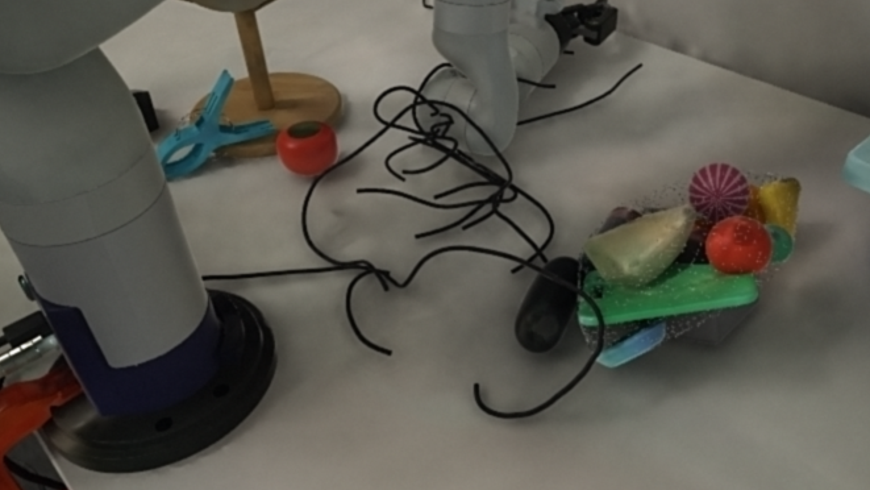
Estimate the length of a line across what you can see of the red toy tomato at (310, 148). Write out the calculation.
Physical size ≈ 5.9 cm
Edges: (276, 148), (339, 148)
Size in the image = 339 - 276 = 63 px
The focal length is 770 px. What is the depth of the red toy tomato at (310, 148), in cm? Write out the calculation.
Distance from the camera = focal length × physical size / size in the image = 770 × 5.9 / 63 = 72.1 cm
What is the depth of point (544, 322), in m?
0.542
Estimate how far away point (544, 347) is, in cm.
54.4
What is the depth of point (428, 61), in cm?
94.9
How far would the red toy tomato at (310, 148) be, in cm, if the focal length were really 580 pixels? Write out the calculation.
Distance from the camera = focal length × physical size / size in the image = 580 × 5.9 / 63 = 54.3 cm
